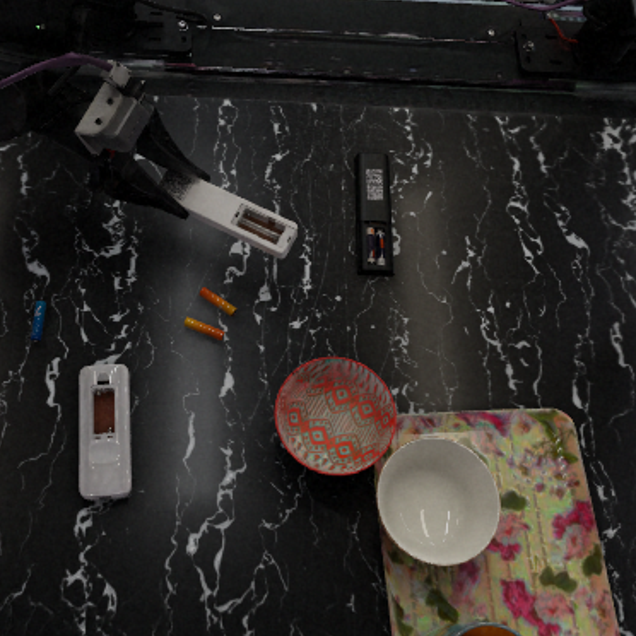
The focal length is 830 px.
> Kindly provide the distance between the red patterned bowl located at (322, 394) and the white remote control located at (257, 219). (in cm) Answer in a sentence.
distance from the red patterned bowl located at (322, 394) to the white remote control located at (257, 219) is roughly 18.9cm
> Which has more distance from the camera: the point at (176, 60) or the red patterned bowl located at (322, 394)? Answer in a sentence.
In terms of distance to the camera, between the red patterned bowl located at (322, 394) and the point at (176, 60) the larger belongs to the point at (176, 60).
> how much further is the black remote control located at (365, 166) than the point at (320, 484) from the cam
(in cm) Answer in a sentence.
The black remote control located at (365, 166) is more remote from the camera than the point at (320, 484) by 12.7cm.
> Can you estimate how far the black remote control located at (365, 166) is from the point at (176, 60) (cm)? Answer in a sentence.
As the crow flies, the point at (176, 60) to the black remote control located at (365, 166) is 26.8cm.
